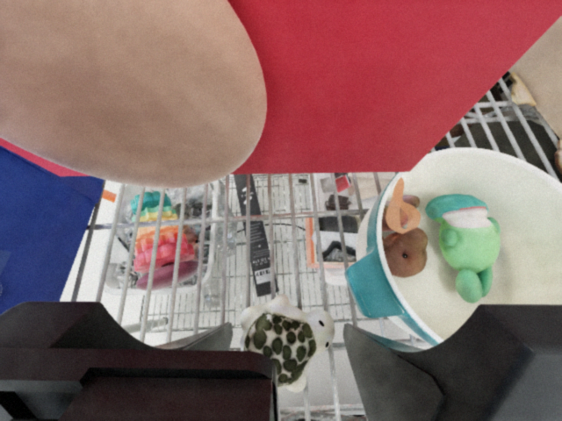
How should I move, left or right, to get my gripper in line with the green toy located at (x=461, y=236)? -> Right.
How far left/right, up/down and in/out from the fingertips is the point at (x=401, y=271)? No need to be exact. -> 8 cm to the right, then 3 cm up, then 2 cm forward.
would 4.7 cm of forward travel leave the gripper short of the green toy located at (x=461, y=236) -> No.
How far is it from the fingertips to the point at (x=440, y=305)? No need to be exact. -> About 12 cm.
Is the point at (x=504, y=234) less than 40 cm from where the fingers end? -> Yes.
